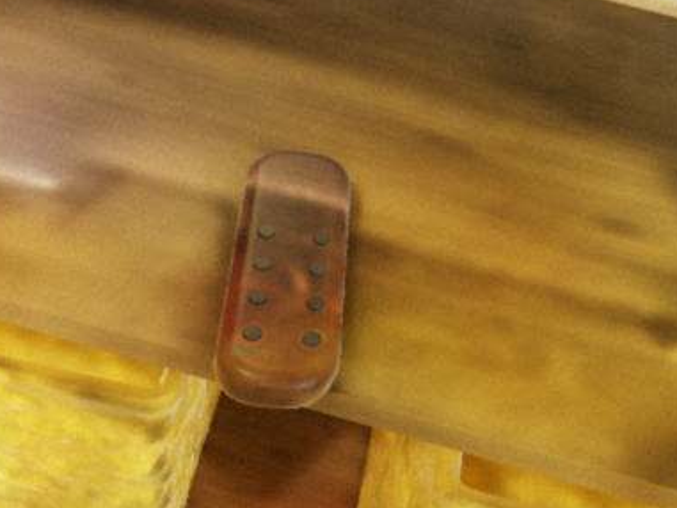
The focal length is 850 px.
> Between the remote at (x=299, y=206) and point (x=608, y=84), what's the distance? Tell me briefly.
Looks like 22.0 centimetres.
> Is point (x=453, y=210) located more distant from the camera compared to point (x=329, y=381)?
Yes
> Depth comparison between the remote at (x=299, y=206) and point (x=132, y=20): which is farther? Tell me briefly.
Point (x=132, y=20) is deeper.
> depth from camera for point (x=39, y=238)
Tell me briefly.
Its depth is about 32.8 centimetres.
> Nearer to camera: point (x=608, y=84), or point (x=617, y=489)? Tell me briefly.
Point (x=617, y=489) is nearer.
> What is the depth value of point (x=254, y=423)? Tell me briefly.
Approximately 70.7 centimetres.
